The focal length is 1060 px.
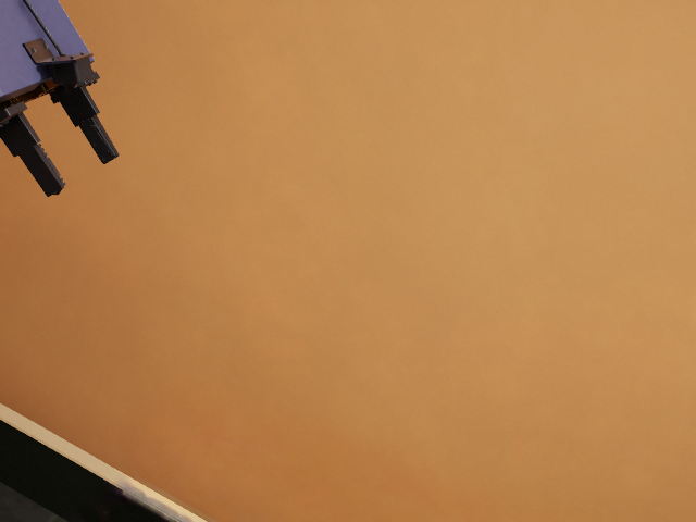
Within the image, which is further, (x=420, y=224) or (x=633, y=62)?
(x=420, y=224)

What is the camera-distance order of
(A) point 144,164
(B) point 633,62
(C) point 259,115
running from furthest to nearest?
(A) point 144,164
(C) point 259,115
(B) point 633,62

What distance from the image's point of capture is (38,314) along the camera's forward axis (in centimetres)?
150.5

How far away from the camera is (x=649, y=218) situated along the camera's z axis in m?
1.137

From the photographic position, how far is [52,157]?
141.2 centimetres

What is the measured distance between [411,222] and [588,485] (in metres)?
0.377

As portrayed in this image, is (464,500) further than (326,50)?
Yes

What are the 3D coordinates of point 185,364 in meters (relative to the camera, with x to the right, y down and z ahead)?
(-0.219, 0.140, 1.434)

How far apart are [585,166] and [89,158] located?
0.643 metres

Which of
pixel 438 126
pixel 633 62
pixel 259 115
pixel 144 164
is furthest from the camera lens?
pixel 144 164

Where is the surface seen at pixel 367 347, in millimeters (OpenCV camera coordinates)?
(24, 107, 1318)

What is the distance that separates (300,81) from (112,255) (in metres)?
0.376

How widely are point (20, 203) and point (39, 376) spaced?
0.853 ft

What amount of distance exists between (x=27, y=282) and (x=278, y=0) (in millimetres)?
566

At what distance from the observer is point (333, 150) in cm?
125.4

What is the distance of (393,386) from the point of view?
132.1 centimetres

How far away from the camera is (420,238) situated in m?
1.246

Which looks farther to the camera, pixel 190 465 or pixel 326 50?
pixel 190 465

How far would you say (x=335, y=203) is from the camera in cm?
127.4

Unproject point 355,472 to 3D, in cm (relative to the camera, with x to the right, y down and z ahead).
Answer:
(0.9, 27.5, 138.2)

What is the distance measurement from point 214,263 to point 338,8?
371 mm

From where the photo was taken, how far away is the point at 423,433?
1325mm

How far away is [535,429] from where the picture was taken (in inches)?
49.80
